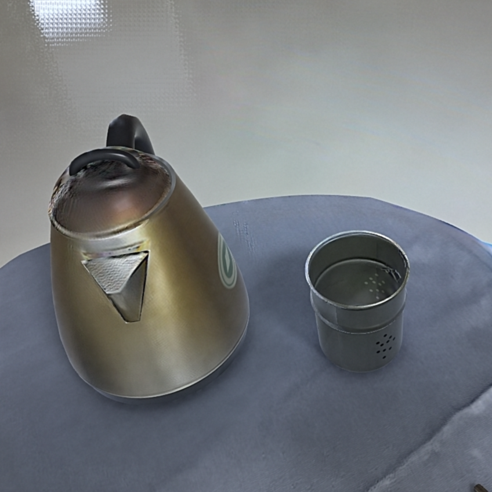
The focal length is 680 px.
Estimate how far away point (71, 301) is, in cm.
52.9
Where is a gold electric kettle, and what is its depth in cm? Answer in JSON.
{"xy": [184, 299], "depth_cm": 53.4}
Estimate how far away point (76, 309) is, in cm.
52.9
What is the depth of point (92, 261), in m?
0.486
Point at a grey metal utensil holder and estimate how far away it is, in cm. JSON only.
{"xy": [366, 278], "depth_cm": 62.8}
